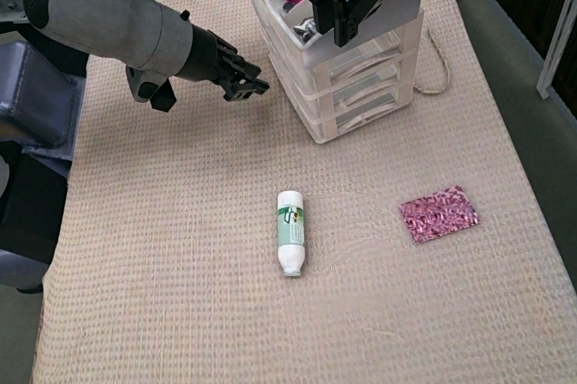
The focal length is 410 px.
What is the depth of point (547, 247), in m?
0.50
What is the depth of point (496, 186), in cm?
54.8
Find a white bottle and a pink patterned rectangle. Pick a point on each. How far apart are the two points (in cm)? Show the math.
White bottle: pixel (290, 228), depth ≈ 55.1 cm
Pink patterned rectangle: pixel (455, 214), depth ≈ 54.0 cm
Gap in the image plane ≈ 21.8 cm
Depth gap = 55.1 − 54.0 = 1.1 cm
Total distance = √(gap in the image plane² + depth gap²) = √(21.8² + 1.1²) = 21.8 cm
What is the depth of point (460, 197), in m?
0.55
